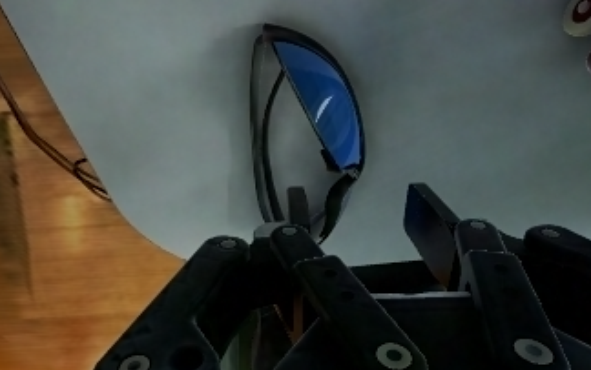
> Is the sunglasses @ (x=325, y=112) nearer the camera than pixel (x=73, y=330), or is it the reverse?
the sunglasses @ (x=325, y=112)
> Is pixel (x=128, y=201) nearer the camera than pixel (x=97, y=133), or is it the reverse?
pixel (x=97, y=133)
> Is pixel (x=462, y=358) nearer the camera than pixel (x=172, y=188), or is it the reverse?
pixel (x=462, y=358)
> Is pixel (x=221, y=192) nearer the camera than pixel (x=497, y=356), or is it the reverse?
pixel (x=497, y=356)
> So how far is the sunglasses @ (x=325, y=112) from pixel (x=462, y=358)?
about 11.7 centimetres
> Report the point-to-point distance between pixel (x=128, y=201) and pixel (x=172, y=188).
about 2.9 centimetres
